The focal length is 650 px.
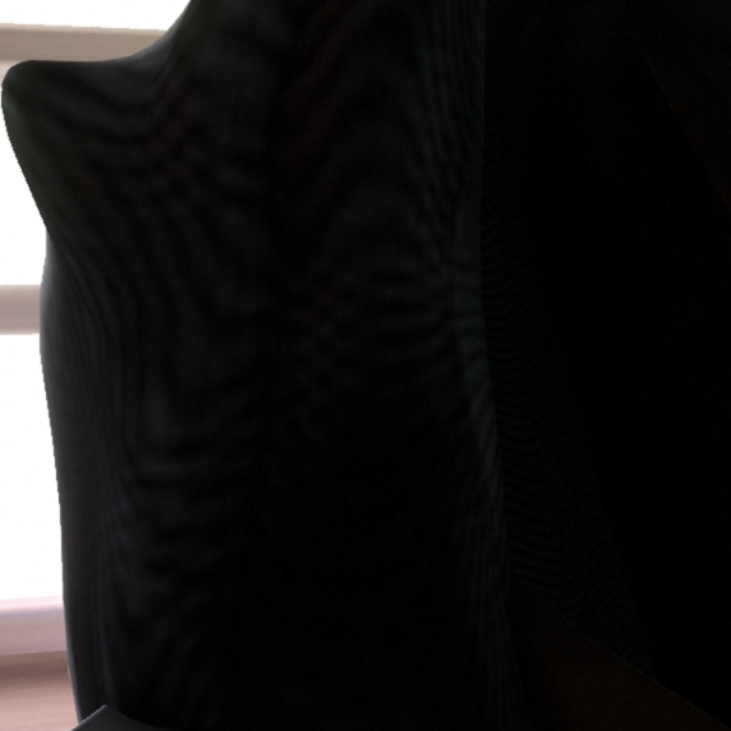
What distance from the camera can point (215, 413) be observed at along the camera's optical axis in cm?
6.7

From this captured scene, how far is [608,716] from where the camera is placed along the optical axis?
60mm

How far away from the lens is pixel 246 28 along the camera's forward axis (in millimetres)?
69

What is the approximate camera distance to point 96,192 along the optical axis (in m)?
0.074

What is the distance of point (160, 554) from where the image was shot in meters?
0.061

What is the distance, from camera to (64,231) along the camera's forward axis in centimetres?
7.4

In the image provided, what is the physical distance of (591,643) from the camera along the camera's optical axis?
75mm

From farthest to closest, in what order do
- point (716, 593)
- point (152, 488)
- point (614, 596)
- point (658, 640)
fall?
1. point (614, 596)
2. point (658, 640)
3. point (716, 593)
4. point (152, 488)

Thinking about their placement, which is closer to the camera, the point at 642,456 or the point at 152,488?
the point at 152,488

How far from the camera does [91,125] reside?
7.4cm

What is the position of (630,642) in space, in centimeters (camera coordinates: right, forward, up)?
(8.0, 19.7, -8.3)

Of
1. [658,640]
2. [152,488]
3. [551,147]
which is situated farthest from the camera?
[551,147]

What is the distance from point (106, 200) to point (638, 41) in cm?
6.3

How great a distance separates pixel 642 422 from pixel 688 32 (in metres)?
0.084

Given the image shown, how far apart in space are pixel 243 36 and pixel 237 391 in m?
0.038

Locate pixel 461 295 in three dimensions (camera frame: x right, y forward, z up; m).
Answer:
(0.014, 0.092, 0.010)

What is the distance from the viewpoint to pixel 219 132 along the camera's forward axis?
0.072 metres

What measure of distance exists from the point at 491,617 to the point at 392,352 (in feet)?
0.107

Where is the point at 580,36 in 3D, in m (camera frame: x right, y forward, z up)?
(0.053, 0.158, 0.081)

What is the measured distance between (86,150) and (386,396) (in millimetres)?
44

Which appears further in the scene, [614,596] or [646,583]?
[614,596]
